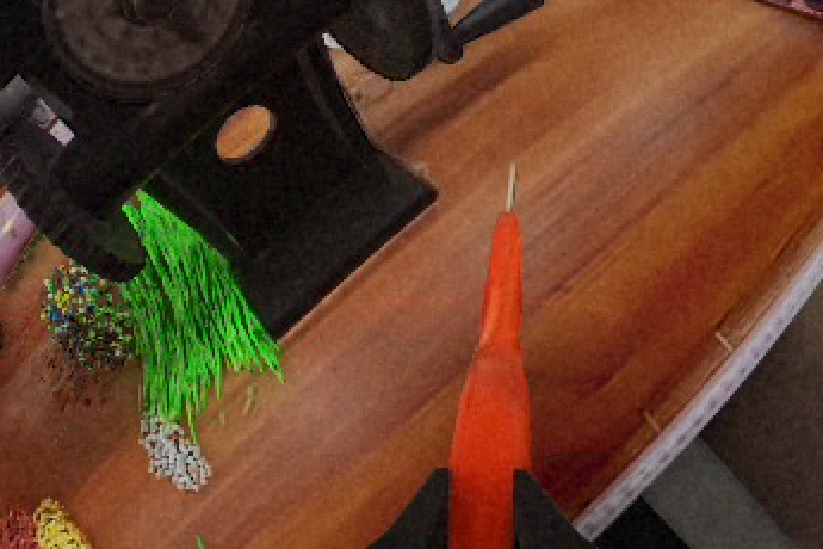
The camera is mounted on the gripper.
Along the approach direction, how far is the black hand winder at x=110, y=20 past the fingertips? 0.7 inches.
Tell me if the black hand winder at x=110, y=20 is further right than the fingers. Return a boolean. False
